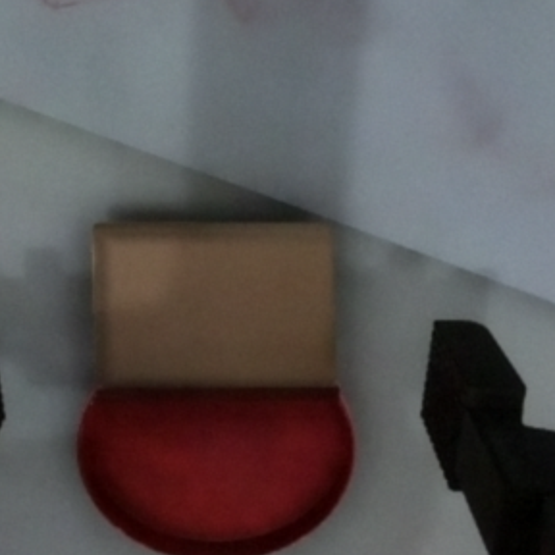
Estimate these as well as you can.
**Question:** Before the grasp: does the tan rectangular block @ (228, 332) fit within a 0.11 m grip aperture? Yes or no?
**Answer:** Yes

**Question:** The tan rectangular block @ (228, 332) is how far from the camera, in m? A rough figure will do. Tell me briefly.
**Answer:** In this image, the depth of the tan rectangular block @ (228, 332) is roughly 0.13 m.

